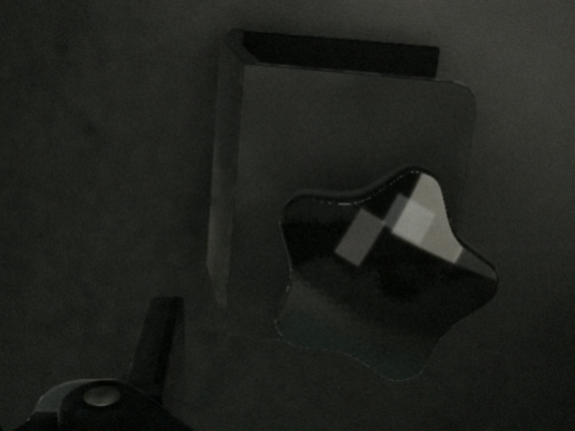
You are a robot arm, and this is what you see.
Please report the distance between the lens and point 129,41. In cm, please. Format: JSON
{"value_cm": 29.6}
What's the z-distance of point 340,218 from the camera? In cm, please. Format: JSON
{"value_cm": 18.1}
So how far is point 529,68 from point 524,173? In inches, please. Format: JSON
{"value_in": 1.5}
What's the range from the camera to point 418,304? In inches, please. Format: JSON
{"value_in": 7.3}
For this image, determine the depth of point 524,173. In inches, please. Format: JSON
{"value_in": 12.0}
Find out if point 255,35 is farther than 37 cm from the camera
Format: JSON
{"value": false}
